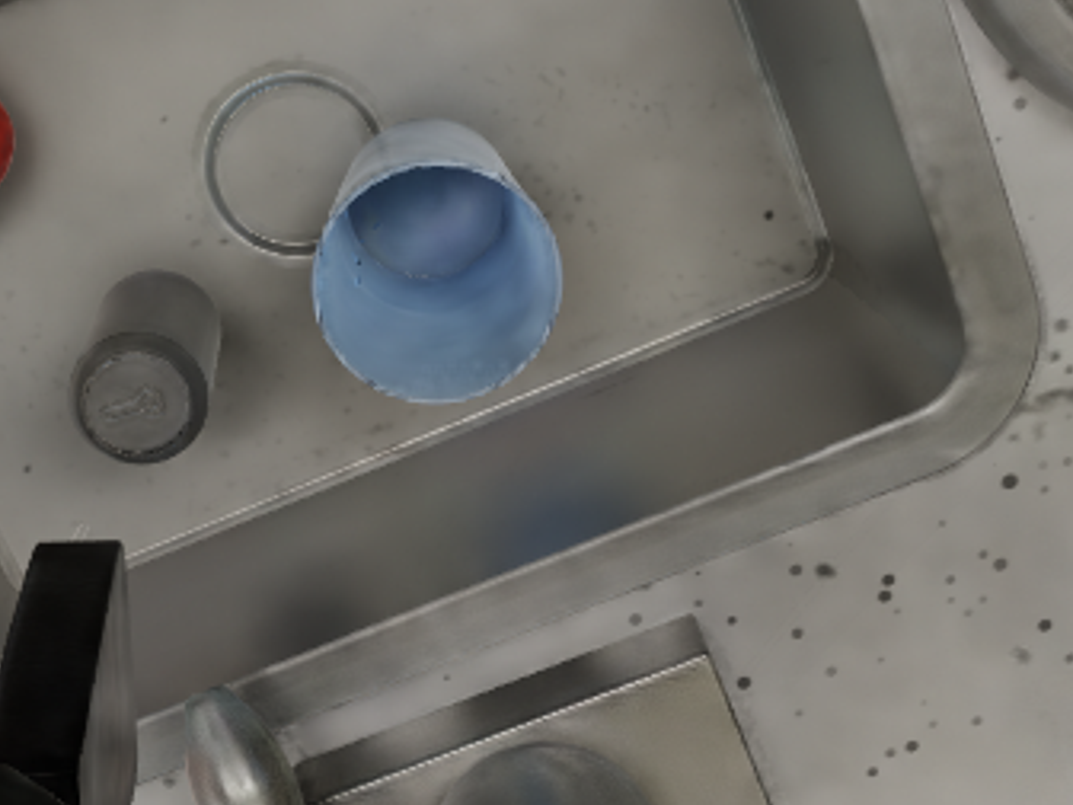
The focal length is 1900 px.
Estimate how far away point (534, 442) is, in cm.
42.2
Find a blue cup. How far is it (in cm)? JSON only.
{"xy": [426, 321], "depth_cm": 40.5}
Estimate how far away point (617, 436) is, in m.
0.409
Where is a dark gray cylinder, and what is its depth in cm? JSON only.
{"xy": [122, 416], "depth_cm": 38.2}
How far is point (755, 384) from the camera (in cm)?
40.4
